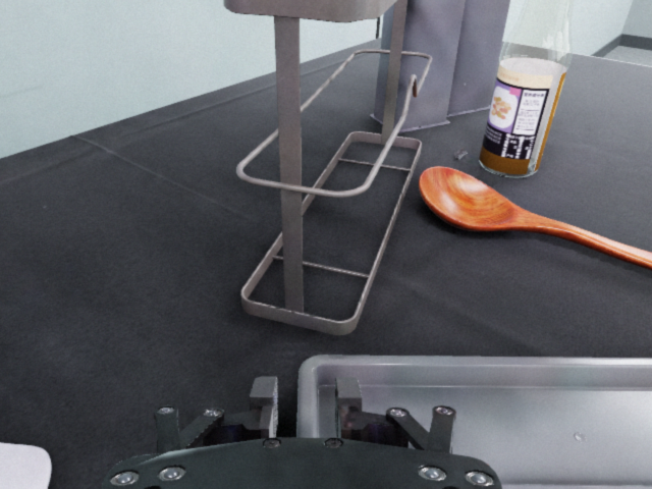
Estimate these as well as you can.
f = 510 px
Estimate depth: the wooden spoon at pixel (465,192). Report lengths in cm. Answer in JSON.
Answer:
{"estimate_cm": 36.6}
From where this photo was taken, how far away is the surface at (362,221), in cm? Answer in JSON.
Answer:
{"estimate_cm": 34.7}
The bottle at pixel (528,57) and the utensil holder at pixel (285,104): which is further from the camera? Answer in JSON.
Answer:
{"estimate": "bottle"}
